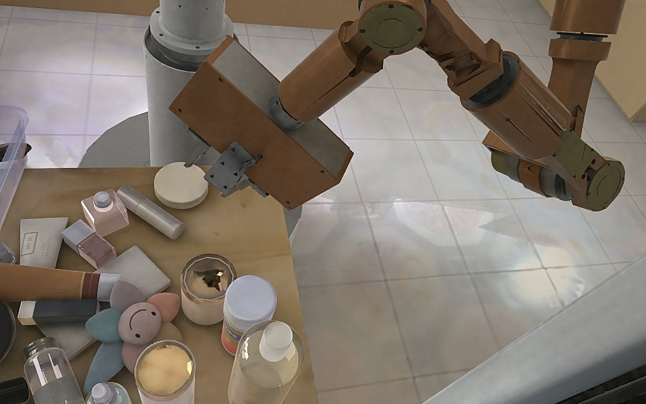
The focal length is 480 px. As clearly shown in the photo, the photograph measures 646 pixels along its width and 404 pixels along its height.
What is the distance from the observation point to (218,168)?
1.492 ft

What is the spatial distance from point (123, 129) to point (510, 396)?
115.9 cm

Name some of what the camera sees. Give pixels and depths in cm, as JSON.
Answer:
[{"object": "cream round compact", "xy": [170, 188], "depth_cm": 66.7}, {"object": "small bottle", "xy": [87, 250], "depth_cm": 58.0}, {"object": "orange tube", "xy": [21, 277], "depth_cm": 52.1}]

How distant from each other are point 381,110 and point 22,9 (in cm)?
147.3

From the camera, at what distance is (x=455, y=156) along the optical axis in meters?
1.93

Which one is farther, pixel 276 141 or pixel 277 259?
pixel 277 259

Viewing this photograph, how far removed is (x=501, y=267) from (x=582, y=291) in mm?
300

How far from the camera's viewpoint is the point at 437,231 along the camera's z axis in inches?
66.07

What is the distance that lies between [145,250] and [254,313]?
0.22 m

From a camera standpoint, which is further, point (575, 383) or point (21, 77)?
point (21, 77)

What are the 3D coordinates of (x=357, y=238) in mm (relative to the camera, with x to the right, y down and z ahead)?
(113, 120, 1588)

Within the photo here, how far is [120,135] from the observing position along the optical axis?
1.21 meters

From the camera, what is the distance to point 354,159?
1797 millimetres

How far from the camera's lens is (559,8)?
50.9 centimetres

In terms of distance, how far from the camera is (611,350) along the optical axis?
0.21m

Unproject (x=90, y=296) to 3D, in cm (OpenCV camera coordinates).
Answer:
(-26.0, 10.6, 53.9)

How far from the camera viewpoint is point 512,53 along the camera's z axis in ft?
1.33
